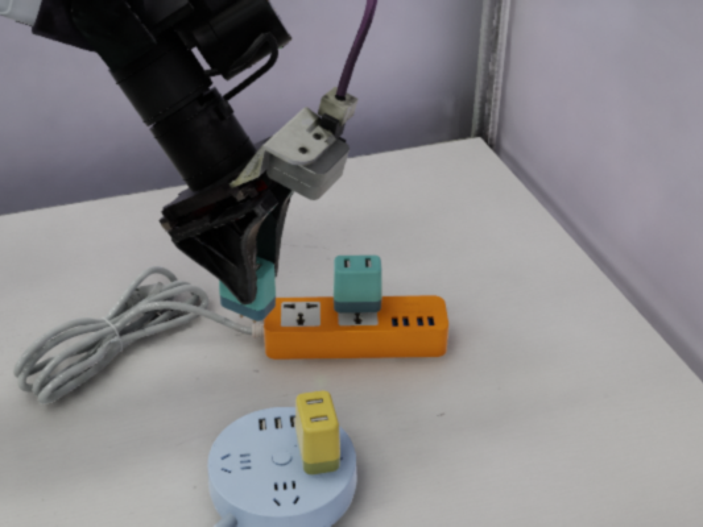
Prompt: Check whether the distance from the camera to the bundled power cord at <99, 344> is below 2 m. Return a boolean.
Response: true

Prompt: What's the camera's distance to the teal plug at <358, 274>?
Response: 0.851 m

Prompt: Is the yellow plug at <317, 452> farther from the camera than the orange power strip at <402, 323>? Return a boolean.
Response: false

